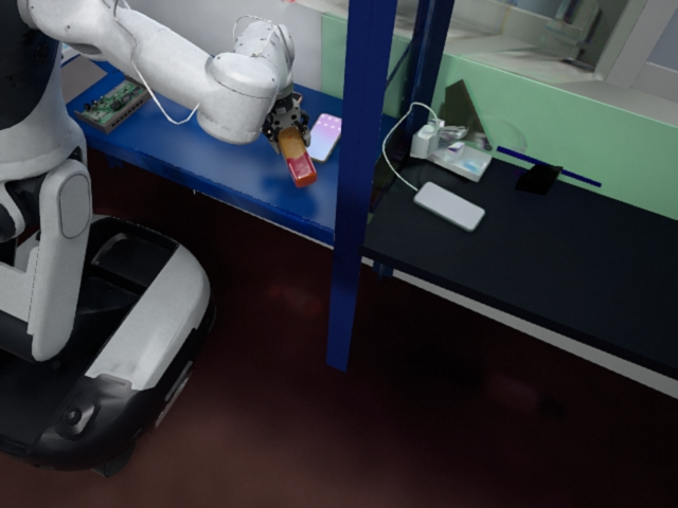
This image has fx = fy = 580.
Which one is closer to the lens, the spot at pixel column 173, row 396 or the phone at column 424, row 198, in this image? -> phone at column 424, row 198
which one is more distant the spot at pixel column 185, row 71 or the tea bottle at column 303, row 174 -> tea bottle at column 303, row 174
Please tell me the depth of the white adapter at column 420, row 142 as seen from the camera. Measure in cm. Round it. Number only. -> 136
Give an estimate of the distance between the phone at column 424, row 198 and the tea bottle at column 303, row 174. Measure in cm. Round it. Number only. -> 29
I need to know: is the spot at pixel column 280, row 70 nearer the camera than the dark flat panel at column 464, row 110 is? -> Yes
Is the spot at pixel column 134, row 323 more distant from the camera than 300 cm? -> No
